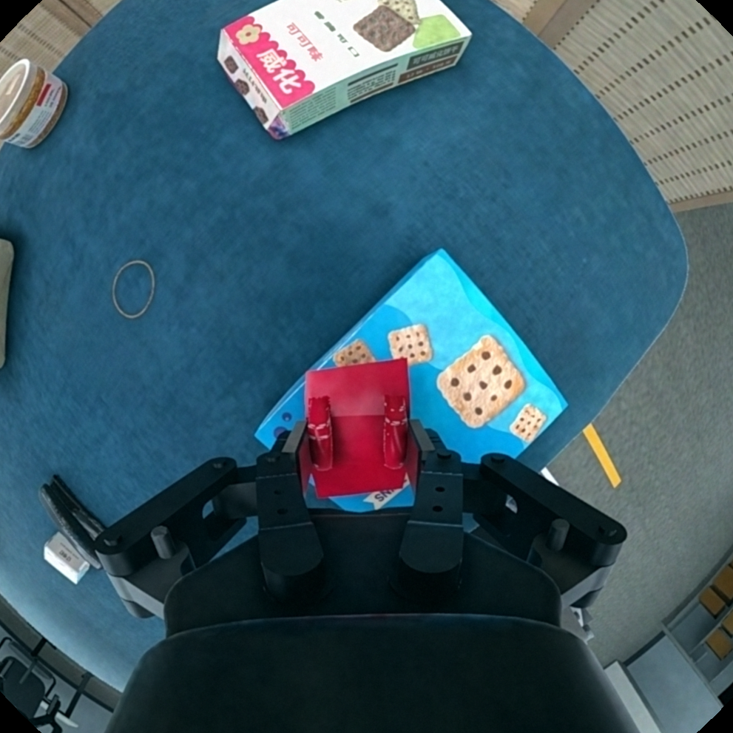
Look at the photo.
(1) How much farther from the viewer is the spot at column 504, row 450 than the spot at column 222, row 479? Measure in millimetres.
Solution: 112 millimeters.
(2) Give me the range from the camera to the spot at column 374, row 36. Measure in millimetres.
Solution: 148 millimeters.
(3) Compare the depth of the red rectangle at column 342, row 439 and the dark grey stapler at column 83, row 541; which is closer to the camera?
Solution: The red rectangle.
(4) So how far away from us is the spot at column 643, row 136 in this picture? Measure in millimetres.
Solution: 389 millimeters.
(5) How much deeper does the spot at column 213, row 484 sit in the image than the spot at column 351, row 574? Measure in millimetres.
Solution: 31 millimeters.
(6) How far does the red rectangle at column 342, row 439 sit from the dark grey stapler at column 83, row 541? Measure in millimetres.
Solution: 332 millimeters.
